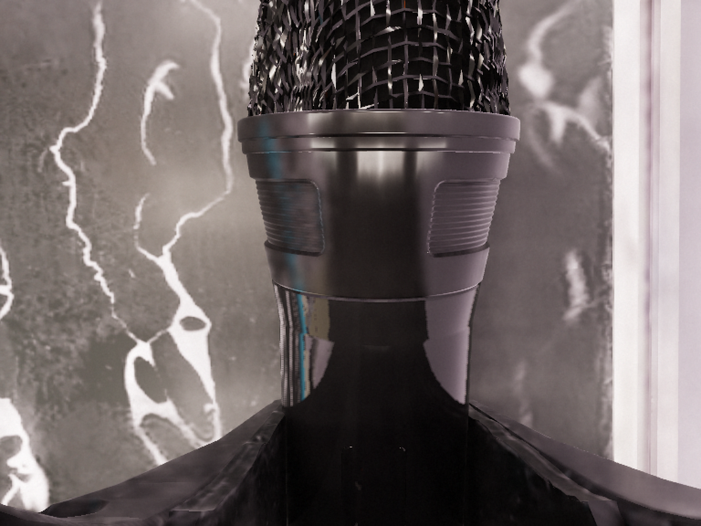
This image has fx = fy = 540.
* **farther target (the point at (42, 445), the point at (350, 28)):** the point at (42, 445)
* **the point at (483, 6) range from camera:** 8.1cm
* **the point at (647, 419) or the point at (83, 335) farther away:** the point at (647, 419)
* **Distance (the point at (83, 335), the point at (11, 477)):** 4.5cm
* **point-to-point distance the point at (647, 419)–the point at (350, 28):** 19.3cm
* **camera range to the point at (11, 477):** 15.1cm
